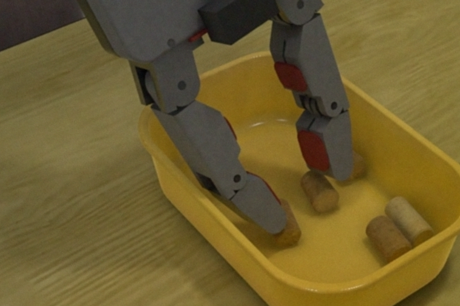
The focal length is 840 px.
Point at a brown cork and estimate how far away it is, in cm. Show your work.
Location: (377, 231)
Edges: (375, 246), (398, 229)
Apparent size = √((398 - 375)² + (246 - 229)²) = 29 px
True size ≈ 2.0 cm
Depth = focal length × true size / apparent size = 840 × 2.0 / 29 = 57.9 cm
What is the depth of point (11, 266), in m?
0.613
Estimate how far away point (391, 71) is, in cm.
77.8
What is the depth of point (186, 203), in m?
0.612
